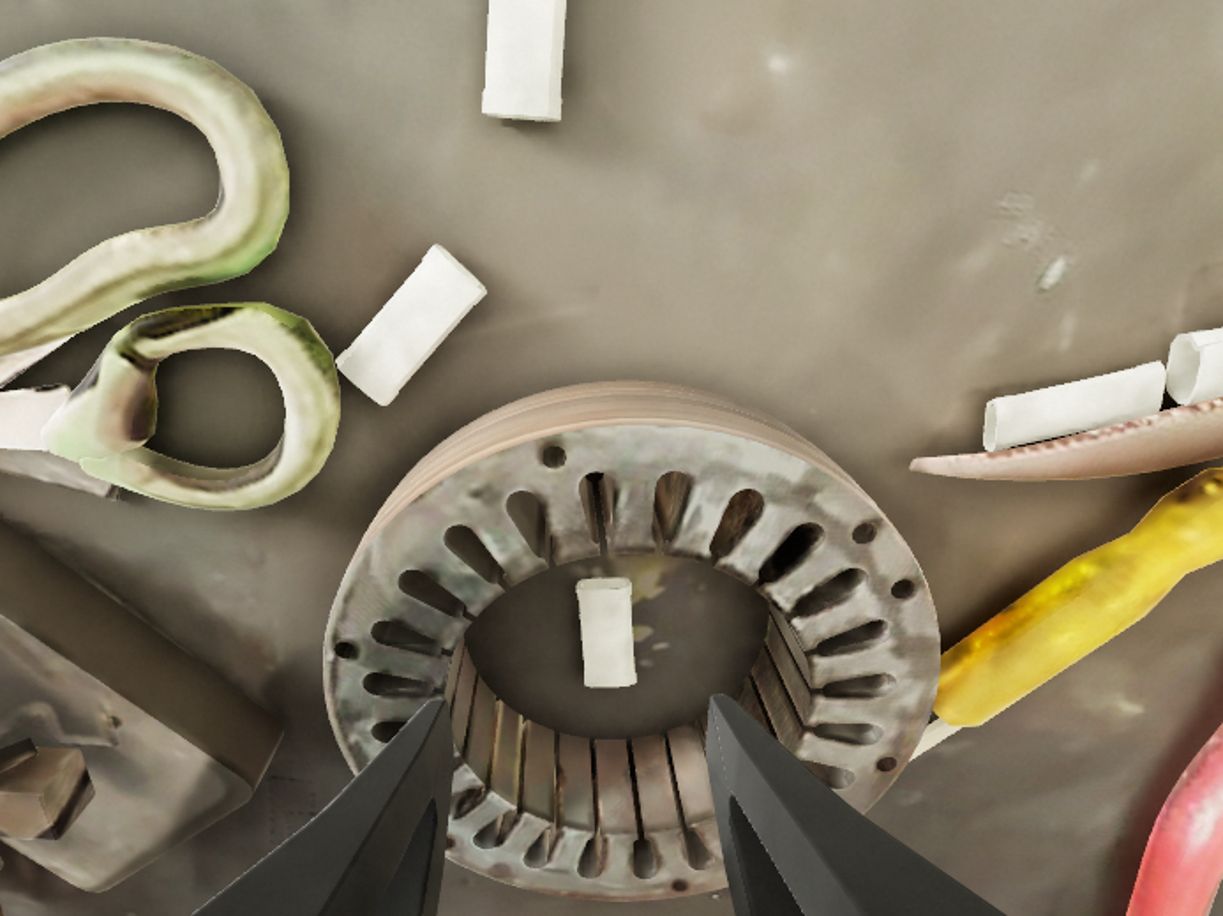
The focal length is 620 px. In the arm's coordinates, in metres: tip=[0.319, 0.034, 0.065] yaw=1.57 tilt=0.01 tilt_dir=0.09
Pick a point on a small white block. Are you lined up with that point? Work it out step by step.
Small white block: at (528, 73)
Where the gripper would land: (572, 564)
Error right in the image ≈ -0.006 m
Error up in the image ≈ 0.102 m
Image right, in the arm's axes = (cos(yaw), sin(yaw)) = (cos(1.57), sin(1.57)) = (0.001, 1.000)
Image up, in the arm's axes = (-sin(yaw), cos(yaw)) = (-1.000, 0.001)
Move = error right × image right + error up × image up = -0.006 × (0.001, 1.000) + 0.102 × (-1.000, 0.001) = (-0.102, -0.006) m
New position = tip + move = (0.319, 0.034) + (-0.102, -0.006) = (0.217, 0.028) m
Length of the move = √((-0.102)² + (-0.006)²) = 0.102 m
Lined up (within 0.02 m)? 0.102 ≥ 0.02, so no
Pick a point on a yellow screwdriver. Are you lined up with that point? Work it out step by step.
Yellow screwdriver: at (1001, 652)
Where the gripper would land: (572, 564)
Error right in the image ≈ 0.098 m
Error up in the image ≈ -0.018 m
Image right, in the arm's axes = (cos(yaw), sin(yaw)) = (cos(1.57), sin(1.57)) = (0.001, 1.000)
Image up, in the arm's axes = (-sin(yaw), cos(yaw)) = (-1.000, 0.001)
Move = error right × image right + error up × image up = 0.098 × (0.001, 1.000) + (-0.018) × (-1.000, 0.001) = (0.018, 0.098) m
New position = tip + move = (0.319, 0.034) + (0.018, 0.098) = (0.337, 0.132) m
Length of the move = √(0.018² + 0.098²) = 0.100 m
Lined up (within 0.02 m)? 0.100 ≥ 0.02, so no
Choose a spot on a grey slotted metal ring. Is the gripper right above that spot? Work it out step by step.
Grey slotted metal ring: at (385, 657)
Where the gripper would land: (572, 564)
Error right in the image ≈ -0.040 m
Error up in the image ≈ -0.004 m
Image right, in the arm's axes = (cos(yaw), sin(yaw)) = (cos(1.57), sin(1.57)) = (0.001, 1.000)
Image up, in the arm's axes = (-sin(yaw), cos(yaw)) = (-1.000, 0.001)
Move = error right × image right + error up × image up = -0.040 × (0.001, 1.000) + (-0.004) × (-1.000, 0.001) = (0.004, -0.040) m
New position = tip + move = (0.319, 0.034) + (0.004, -0.040) = (0.323, -0.006) m
Length of the move = √(0.004² + (-0.040)²) = 0.040 m
Lined up (within 0.02 m)? 0.040 ≥ 0.02, so no
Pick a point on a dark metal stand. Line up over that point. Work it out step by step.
Dark metal stand: at (32, 673)
Where the gripper would land: (572, 564)
Error right in the image ≈ -0.126 m
Error up in the image ≈ -0.014 m
Image right, in the arm's axes = (cos(yaw), sin(yaw)) = (cos(1.57), sin(1.57)) = (0.001, 1.000)
Image up, in the arm's axes = (-sin(yaw), cos(yaw)) = (-1.000, 0.001)
Move = error right × image right + error up × image up = -0.126 × (0.001, 1.000) + (-0.014) × (-1.000, 0.001) = (0.014, -0.126) m
New position = tip + move = (0.319, 0.034) + (0.014, -0.126) = (0.333, -0.092) m
Length of the move = √(0.014² + (-0.126)²) = 0.127 m
Lined up to begin with (within 0.02 m)? 0.127 ≥ 0.02, so no
